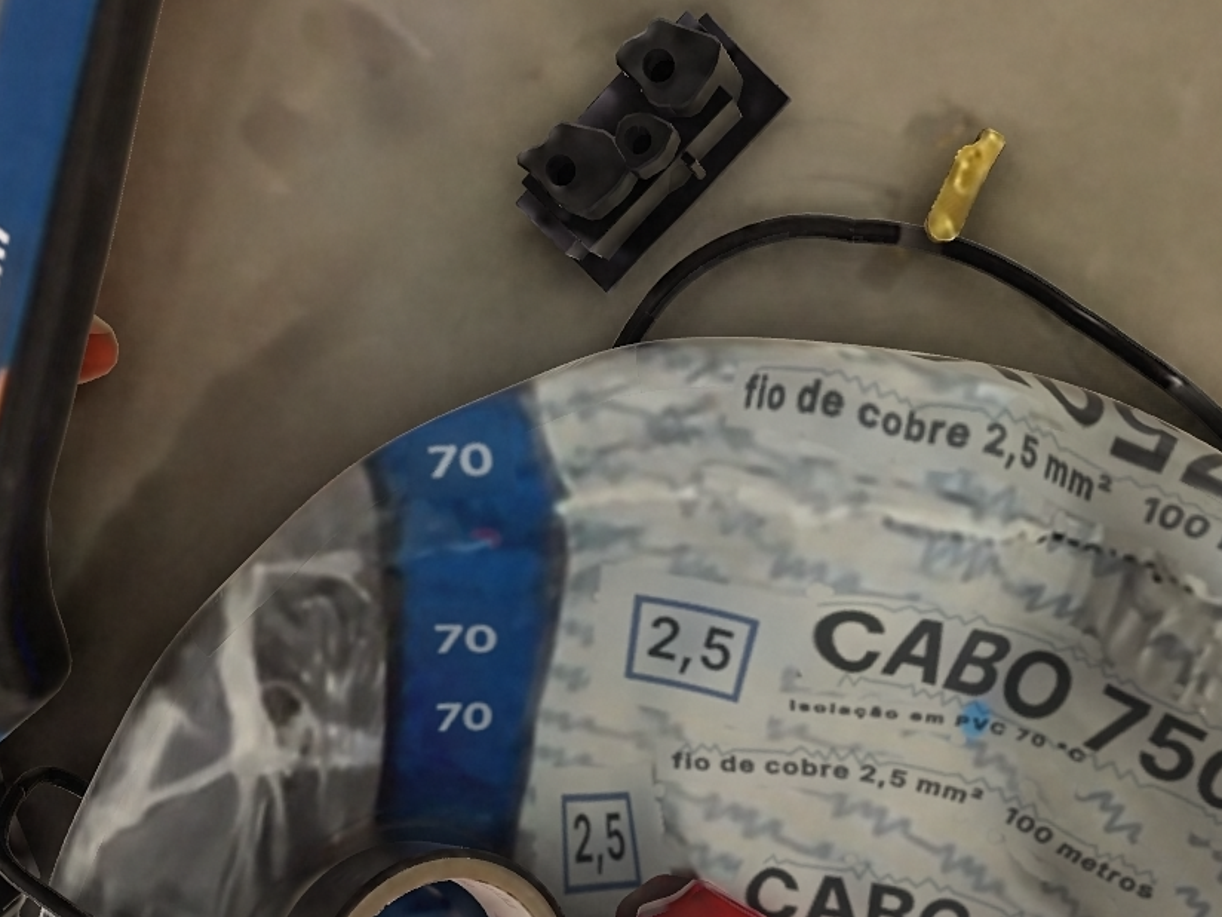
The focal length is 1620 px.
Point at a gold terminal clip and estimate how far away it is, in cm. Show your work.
Location: (948, 229)
Opposite edges: (933, 241), (991, 129)
Size in pixels = √((991 − 933)² + (241 − 129)²) = 126 px
Physical size ≈ 1.8 cm
Depth = focal length × physical size ÷ size in pixels = 1620 × 1.8 ÷ 126 = 23.1 cm
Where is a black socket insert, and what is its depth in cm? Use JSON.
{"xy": [712, 88], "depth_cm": 22.6}
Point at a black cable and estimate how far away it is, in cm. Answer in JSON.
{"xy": [1176, 388], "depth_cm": 24.4}
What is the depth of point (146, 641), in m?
0.27
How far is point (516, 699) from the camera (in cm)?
24.3
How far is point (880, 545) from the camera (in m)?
0.22
